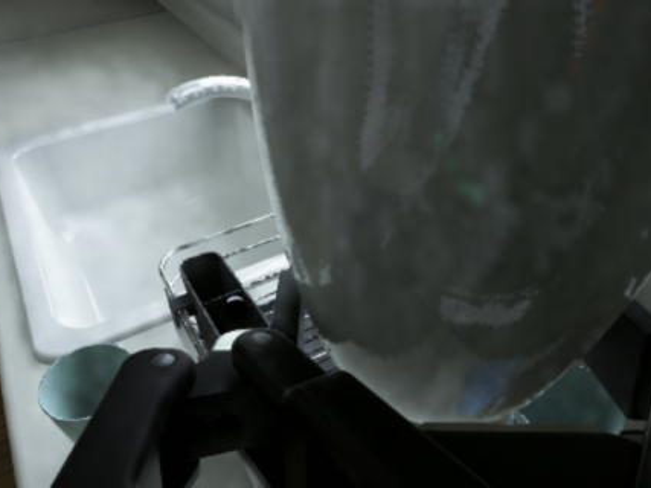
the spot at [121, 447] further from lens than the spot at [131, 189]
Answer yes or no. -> No.
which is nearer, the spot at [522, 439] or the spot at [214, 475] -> The spot at [522, 439].
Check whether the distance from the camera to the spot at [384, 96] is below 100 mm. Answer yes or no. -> Yes.
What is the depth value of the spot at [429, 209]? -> 87 mm.
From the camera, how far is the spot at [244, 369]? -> 110 mm.
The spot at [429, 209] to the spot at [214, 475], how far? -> 580 mm.
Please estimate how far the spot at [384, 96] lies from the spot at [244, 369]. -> 59 mm.
